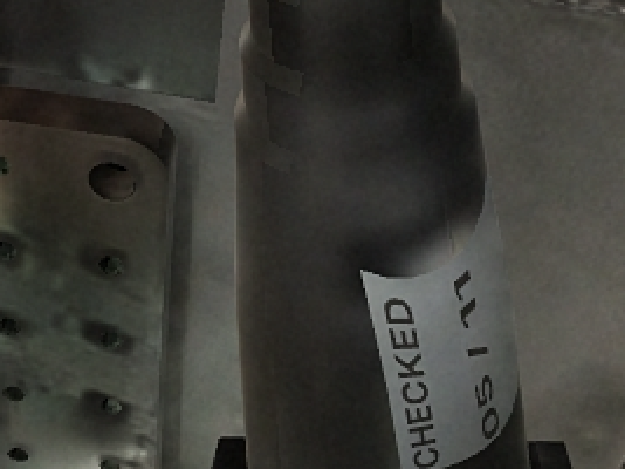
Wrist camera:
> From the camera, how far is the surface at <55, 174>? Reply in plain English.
287 mm.
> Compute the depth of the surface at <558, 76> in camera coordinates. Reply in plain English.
274 mm, roughly.
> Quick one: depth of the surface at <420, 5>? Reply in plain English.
130 mm.
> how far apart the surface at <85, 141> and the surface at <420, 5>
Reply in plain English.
Close to 162 mm.
